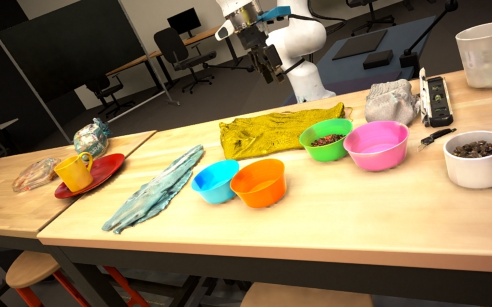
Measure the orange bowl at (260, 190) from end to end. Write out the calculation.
Physical size ≈ 10.1 cm
Edges: (238, 195), (284, 172)
Size in the image = √((284 − 238)² + (195 − 172)²) = 51 px
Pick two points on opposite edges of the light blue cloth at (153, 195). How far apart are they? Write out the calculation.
Physical size ≈ 34.4 cm
Edges: (114, 232), (203, 150)
Size in the image = √((203 − 114)² + (232 − 150)²) = 121 px
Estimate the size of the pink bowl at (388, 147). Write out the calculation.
Physical size ≈ 11.3 cm
Edges: (343, 145), (406, 145)
Size in the image = 406 − 343 = 63 px
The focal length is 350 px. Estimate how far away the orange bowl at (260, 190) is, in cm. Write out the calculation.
Depth = focal length × physical size ÷ size in the image = 350 × 10.1 ÷ 51 = 69.3 cm
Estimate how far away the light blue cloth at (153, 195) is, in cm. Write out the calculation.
Depth = focal length × physical size ÷ size in the image = 350 × 34.4 ÷ 121 = 99.5 cm
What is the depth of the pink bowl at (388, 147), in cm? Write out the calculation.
Depth = focal length × physical size ÷ size in the image = 350 × 11.3 ÷ 63 = 62.8 cm
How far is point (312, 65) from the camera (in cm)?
128.3
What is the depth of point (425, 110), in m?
0.720
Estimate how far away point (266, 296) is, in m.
0.891
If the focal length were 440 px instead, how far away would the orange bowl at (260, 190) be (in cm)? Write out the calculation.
Depth = focal length × physical size ÷ size in the image = 440 × 10.1 ÷ 51 = 87.1 cm
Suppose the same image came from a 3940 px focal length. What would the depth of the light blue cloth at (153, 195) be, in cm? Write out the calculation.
Depth = focal length × physical size ÷ size in the image = 3940 × 34.4 ÷ 121 = 1120.1 cm
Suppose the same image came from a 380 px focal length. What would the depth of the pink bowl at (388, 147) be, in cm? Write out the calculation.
Depth = focal length × physical size ÷ size in the image = 380 × 11.3 ÷ 63 = 68.2 cm
